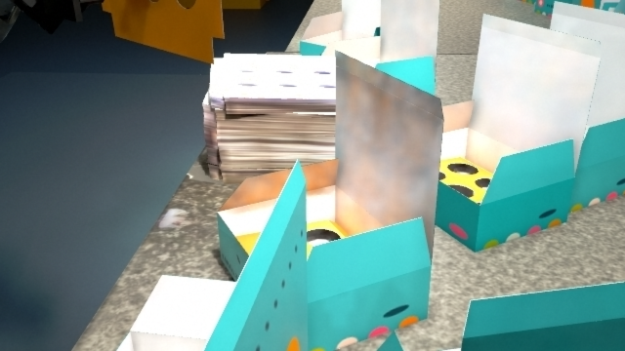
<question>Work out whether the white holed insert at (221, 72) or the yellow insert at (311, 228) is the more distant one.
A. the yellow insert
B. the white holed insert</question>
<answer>B.</answer>
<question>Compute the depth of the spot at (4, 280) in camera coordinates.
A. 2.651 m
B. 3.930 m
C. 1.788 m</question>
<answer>C.</answer>
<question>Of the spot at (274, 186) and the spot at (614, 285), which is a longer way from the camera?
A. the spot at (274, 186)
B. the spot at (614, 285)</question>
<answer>A.</answer>
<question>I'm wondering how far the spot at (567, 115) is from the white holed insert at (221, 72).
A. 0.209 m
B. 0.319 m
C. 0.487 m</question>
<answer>C.</answer>
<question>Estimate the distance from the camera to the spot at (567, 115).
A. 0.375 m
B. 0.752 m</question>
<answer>B.</answer>
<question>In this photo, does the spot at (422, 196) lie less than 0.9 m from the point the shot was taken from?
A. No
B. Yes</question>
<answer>B.</answer>
